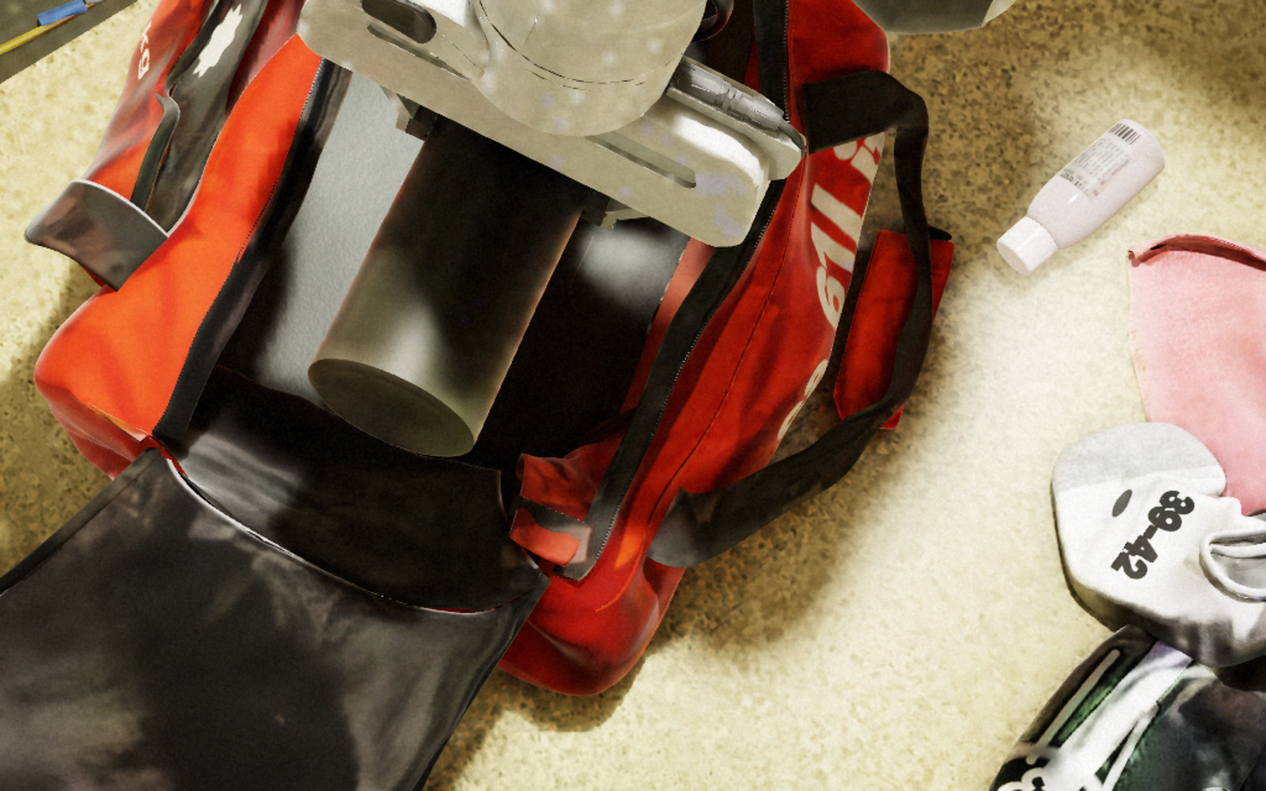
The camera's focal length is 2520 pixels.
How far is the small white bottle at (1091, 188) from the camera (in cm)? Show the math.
True size ≈ 7.4 cm
Edges: (1046, 229), (1152, 135)
Size in pixels = √((1152 - 1046)² + (229 - 135)²) = 142 px
Depth = focal length · true size / size in pixels = 2520 · 7.4 / 142 = 131.3 cm
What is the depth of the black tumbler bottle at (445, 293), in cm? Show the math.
True size ≈ 7.2 cm
Edges: (366, 255), (524, 332)
Size in pixels = √((524 - 366)² + (332 - 255)²) = 176 px
Depth = focal length · true size / size in pixels = 2520 · 7.2 / 176 = 103.1 cm
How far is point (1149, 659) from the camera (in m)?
1.228
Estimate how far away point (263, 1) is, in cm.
117.6
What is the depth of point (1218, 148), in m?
1.319
